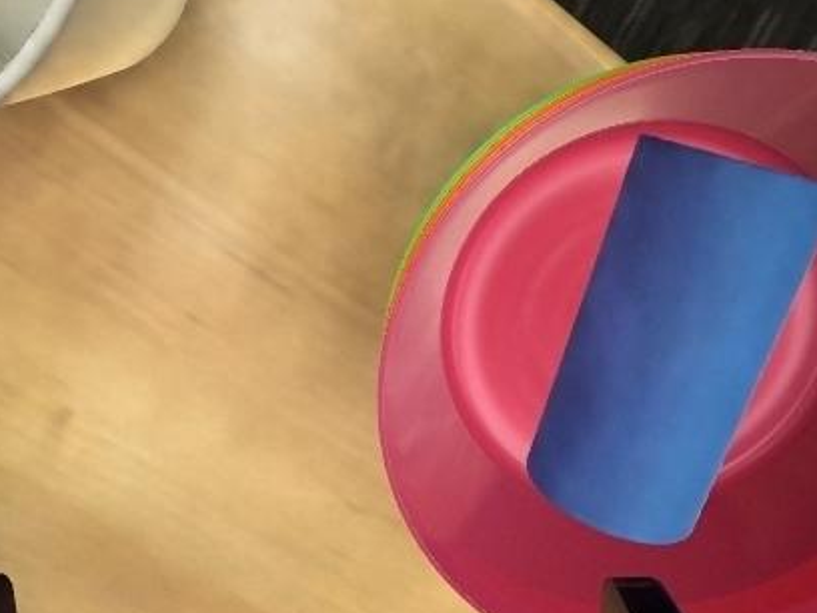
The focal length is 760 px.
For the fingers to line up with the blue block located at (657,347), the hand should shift 6.0cm right.
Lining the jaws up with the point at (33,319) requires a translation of 8.5cm left and 1.8cm up.
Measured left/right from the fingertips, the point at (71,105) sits 6.8cm left.
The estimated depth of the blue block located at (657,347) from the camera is 14.1cm.
